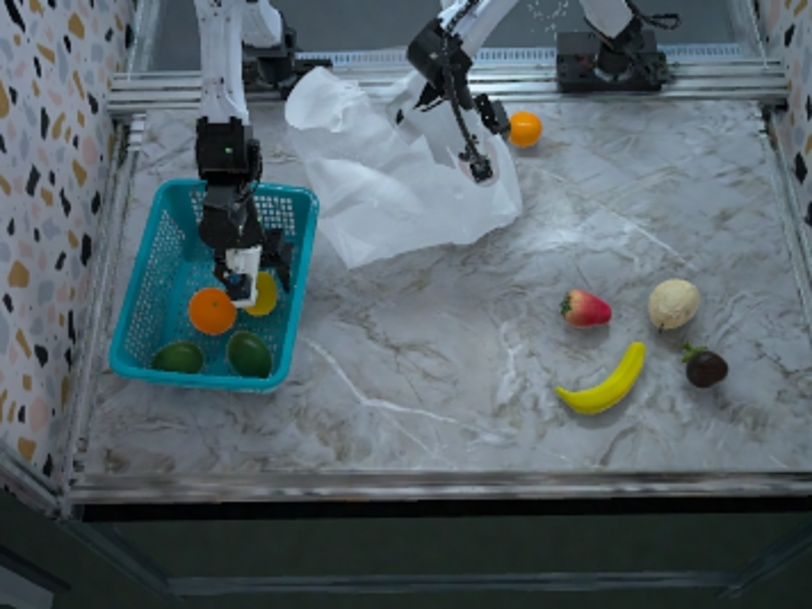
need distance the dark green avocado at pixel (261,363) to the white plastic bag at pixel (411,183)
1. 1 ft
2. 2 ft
1. 1 ft
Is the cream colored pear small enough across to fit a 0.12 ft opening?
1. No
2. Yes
1. No
